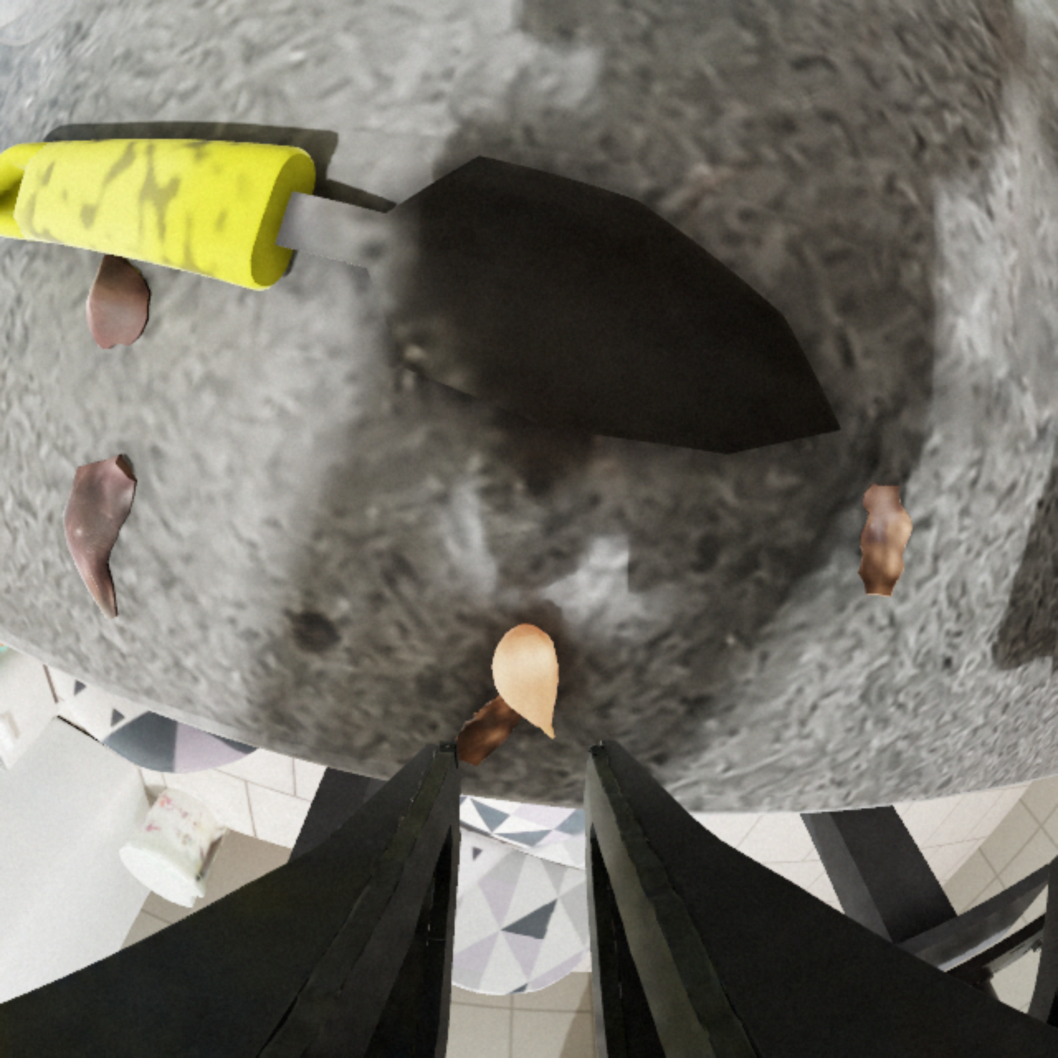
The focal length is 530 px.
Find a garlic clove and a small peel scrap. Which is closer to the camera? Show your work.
Garlic clove: at (519, 667), depth ≈ 10.8 cm
Small peel scrap: at (109, 301), depth ≈ 8.6 cm
Compare the depths: 8.6 < 10.8
Answer: small peel scrap
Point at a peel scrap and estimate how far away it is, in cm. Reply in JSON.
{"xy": [111, 498], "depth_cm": 10.3}
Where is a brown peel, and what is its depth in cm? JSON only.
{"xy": [880, 508], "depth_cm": 10.5}
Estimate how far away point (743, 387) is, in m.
0.096
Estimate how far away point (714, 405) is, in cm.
9.7
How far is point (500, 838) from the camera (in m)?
0.596
